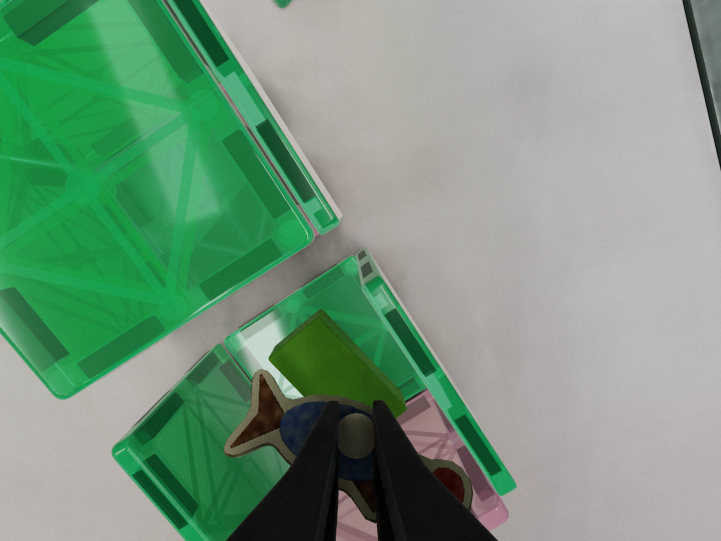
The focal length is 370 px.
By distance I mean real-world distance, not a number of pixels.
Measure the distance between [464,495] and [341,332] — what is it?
81mm

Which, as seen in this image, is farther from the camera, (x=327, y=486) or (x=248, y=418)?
(x=248, y=418)

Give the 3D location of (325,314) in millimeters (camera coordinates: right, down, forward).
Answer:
(-16, 20, 167)

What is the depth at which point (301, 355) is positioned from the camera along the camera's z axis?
0.157 metres

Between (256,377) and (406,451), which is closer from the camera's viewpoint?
(406,451)

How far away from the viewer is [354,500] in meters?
0.101

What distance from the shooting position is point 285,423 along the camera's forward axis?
109 mm

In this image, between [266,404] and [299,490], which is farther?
[266,404]

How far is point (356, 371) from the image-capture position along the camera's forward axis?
6.25 inches

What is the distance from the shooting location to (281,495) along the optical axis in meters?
0.062

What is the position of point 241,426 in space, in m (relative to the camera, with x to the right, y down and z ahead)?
(-0.035, 0.046, 0.109)

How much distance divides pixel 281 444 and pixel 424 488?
57 millimetres

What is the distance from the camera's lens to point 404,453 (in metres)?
0.075

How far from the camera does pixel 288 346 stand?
156 millimetres

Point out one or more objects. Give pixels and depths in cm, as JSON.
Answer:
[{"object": "green square tile", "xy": [414, 344], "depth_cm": 9.5}]

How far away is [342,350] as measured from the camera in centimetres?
15.7

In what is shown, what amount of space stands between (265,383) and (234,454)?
0.069 feet
